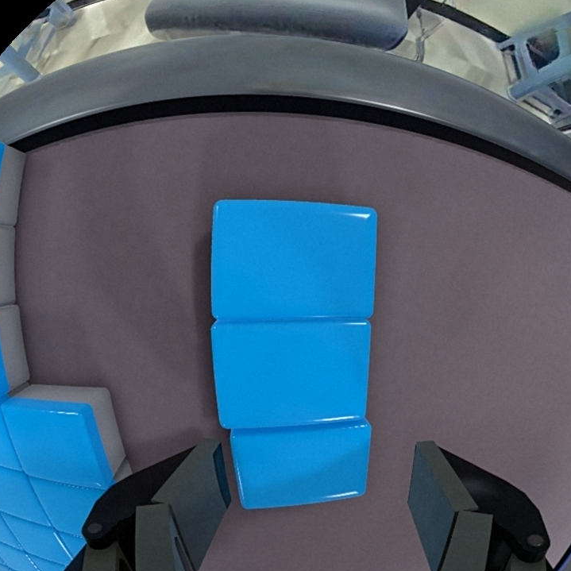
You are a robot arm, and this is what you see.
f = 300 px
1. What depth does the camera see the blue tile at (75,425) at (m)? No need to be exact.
The blue tile at (75,425) sits about 0.08 metres away.
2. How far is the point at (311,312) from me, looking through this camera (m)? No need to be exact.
Depth: 0.09 metres.
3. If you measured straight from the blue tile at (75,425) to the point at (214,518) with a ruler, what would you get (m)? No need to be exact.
It's about 0.06 metres.
